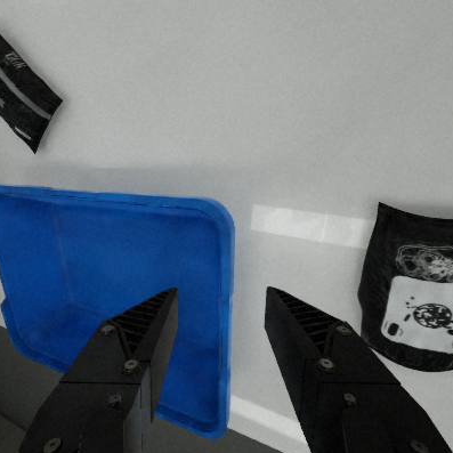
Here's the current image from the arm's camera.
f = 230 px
Input: Is the black packet at 439,286 to the gripper's left or to its right?
Output: Right
Input: How much approach distance remains between the fingertips and the black packet at 439,286? Give it in cm.
Output: ~3.2 cm
Input: What's the distance to point 92,285 from the camera position? Give it in cm.
Output: ~34.9 cm
